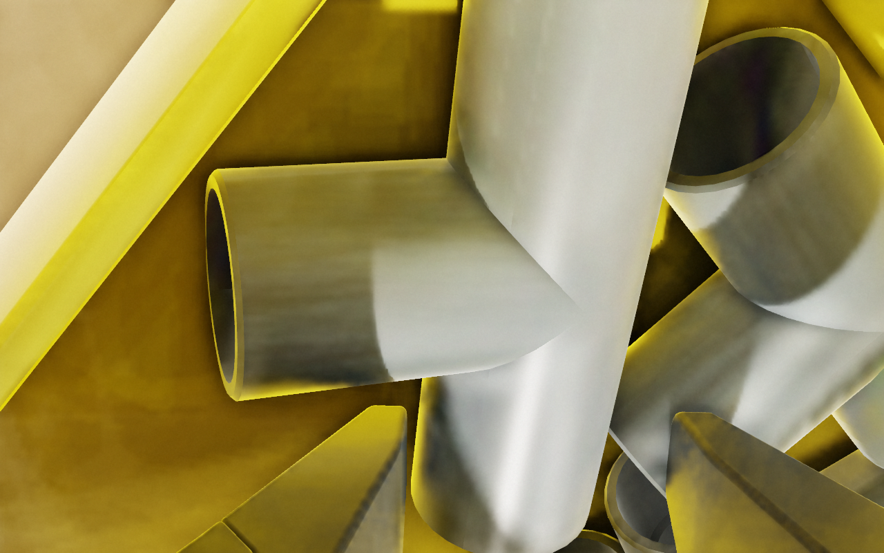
Query: relative position of the point at (687, 154) wrt fingertips in gripper coords
Result: Right by 1.7 cm, then up by 3.2 cm, then forward by 1.0 cm.
Query: For the fingers to point straight at the point at (671, 359), how much horizontal and vertical travel is needed?
Result: Right by 1.6 cm, then up by 0.9 cm.
Query: Does the end effector have to travel left to line up with the point at (854, 438)? (Y/N)
Result: N.
Query: Camera-to-point at (671, 359) range?
Result: 11.4 cm.
Query: 0.9 cm forward along the gripper axis — would that still leave it short of the point at (854, 438)? (Y/N)
Result: Y.
